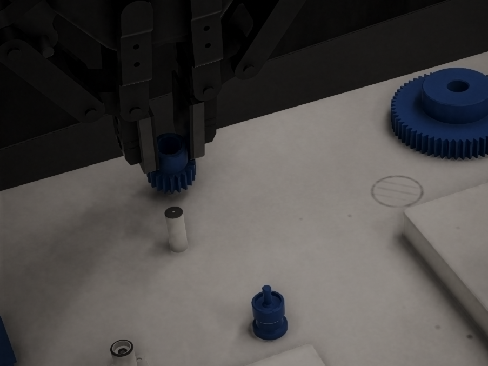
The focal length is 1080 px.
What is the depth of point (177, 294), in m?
0.439
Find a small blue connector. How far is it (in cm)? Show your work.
Pixel: (267, 313)
Opposite edges: (253, 314), (285, 310)
Span in pixels = sqrt((285 - 253)^2 + (314 - 310)^2) = 32 px
Real span: about 1.2 cm
Distance from the camera = focal length * real span / span in pixels = 1080 * 1.2 / 32 = 40.5 cm
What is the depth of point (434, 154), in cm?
50.1
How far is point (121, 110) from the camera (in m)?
0.434
